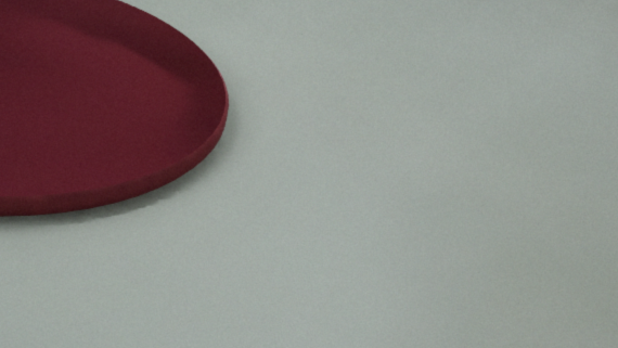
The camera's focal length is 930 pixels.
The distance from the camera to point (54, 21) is 183 millimetres.
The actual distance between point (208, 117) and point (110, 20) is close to 42 millimetres.
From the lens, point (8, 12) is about 182 millimetres away.
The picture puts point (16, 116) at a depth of 148 millimetres.
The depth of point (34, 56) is 168 millimetres.
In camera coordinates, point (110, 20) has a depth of 190 millimetres.
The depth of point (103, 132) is 150 millimetres.
